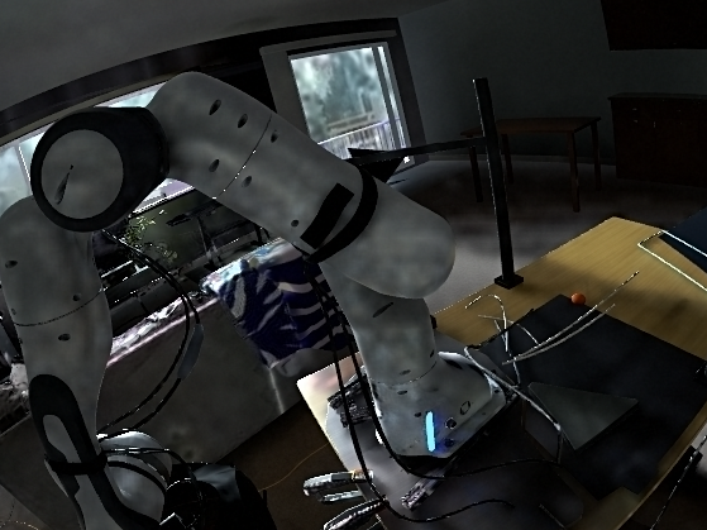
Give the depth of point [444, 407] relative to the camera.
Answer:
It's about 56.6 cm away.
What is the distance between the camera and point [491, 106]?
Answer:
The camera is 87.1 cm from point [491, 106].
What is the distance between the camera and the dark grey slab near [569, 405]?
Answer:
Around 60.8 cm.
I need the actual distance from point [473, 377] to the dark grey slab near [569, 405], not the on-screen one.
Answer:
Straight line: 19.4 cm.
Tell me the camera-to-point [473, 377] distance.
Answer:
That's 60.2 cm.
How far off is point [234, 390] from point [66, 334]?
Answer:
Around 126.9 cm, point to point.
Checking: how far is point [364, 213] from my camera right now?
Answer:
Around 40.2 cm.
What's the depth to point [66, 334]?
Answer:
I'd say 32.6 cm.
